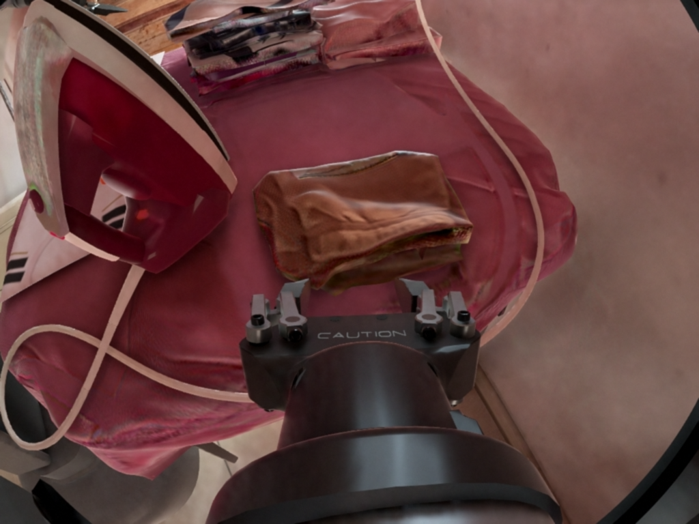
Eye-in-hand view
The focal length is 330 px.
what is distance between the cord at x=133, y=271 and the folded clothes at x=191, y=48
Roughly is fine. -> 32cm
which is deeper the folded brown shorts at x=382, y=222 or the folded clothes at x=191, y=48 -> the folded clothes
At what distance from the camera does point x=135, y=99 appear? Roughly is fine. -> 15cm
Point x=69, y=52 or the folded white garment at x=246, y=24: which one is nearer the camera? -> point x=69, y=52
What is the distance between the camera and point x=30, y=140? Roughly is fine. -> 11cm
Which is closer to the camera if you compare the cord at x=133, y=271 and point x=38, y=464? -> the cord at x=133, y=271
Is the camera more than 50cm away from point x=337, y=213? (Y/N) -> N
The folded brown shorts at x=382, y=222 from the folded white garment at x=246, y=24, distance? Roughly is fine. -> 35cm
